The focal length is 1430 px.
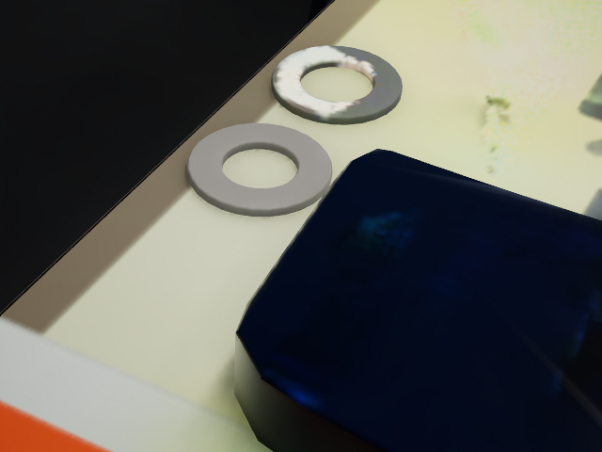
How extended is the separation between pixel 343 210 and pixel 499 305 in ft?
0.229

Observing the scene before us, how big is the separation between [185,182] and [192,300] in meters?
0.070

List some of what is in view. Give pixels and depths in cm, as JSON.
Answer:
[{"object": "grey ring", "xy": [311, 178], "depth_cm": 56.8}]

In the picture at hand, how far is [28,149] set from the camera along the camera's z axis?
1838mm

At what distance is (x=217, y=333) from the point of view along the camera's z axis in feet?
1.648

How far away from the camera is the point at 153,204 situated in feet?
1.827

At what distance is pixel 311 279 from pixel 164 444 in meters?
0.074

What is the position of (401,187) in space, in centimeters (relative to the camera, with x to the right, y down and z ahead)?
(3.7, -1.4, 52.2)

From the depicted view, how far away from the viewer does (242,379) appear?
46.7cm

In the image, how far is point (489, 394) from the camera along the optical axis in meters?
0.443

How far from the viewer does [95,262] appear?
52.9 centimetres

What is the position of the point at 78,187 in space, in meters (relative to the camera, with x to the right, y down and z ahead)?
(-0.277, -0.047, 1.781)

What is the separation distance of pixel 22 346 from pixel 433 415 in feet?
0.489

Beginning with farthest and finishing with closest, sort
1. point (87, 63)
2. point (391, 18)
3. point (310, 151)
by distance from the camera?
point (87, 63) > point (391, 18) > point (310, 151)

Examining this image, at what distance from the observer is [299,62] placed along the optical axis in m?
0.633

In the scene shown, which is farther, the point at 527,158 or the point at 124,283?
the point at 527,158

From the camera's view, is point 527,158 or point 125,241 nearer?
point 125,241

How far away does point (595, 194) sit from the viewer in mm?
575
